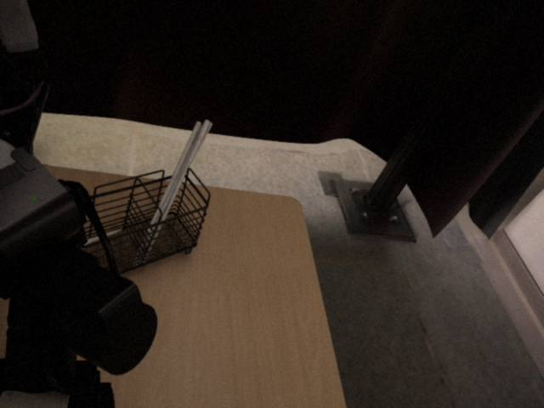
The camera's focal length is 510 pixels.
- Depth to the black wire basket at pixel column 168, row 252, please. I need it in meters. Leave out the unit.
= 0.82
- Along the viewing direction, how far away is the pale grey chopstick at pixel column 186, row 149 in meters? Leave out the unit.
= 0.79
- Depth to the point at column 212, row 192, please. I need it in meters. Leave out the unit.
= 0.98
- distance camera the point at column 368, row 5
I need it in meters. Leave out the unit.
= 1.58
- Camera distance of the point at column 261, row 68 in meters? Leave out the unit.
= 1.66
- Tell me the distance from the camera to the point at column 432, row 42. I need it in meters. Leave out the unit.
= 1.70
